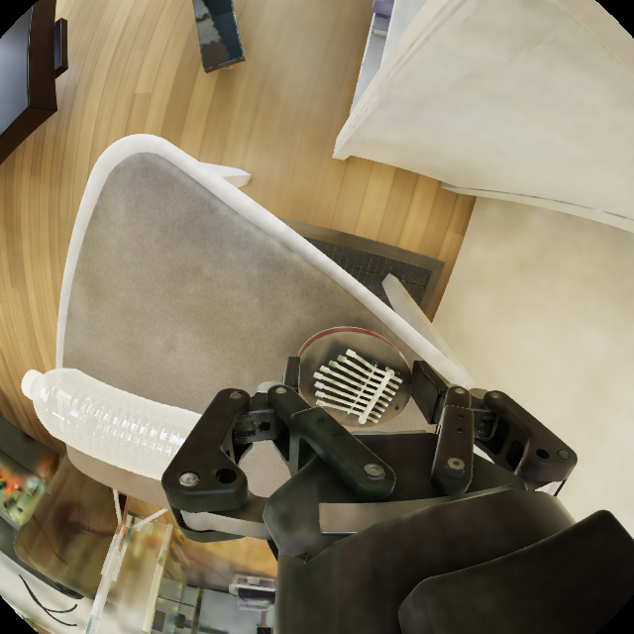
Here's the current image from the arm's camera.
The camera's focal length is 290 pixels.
### Which of the two, point x=483, y=449 or the translucent plastic bottle located at x=77, y=414, is further from the camera?
The translucent plastic bottle located at x=77, y=414

### From this vantage point, how far off is point x=417, y=70?
Approximately 10.3 centimeters

### For point x=68, y=330 and point x=109, y=557, whose distance to the camera is larger?
Point x=109, y=557

### Where along the depth axis is point x=553, y=159, counting from the camera?
Approximately 14.8 centimeters

### I'd like to know the distance between point x=68, y=330 and the translucent plastic bottle located at x=77, y=414.
Approximately 8.4 centimeters

### Which lies at the greater depth: point x=101, y=264 or point x=340, y=43?
Point x=340, y=43

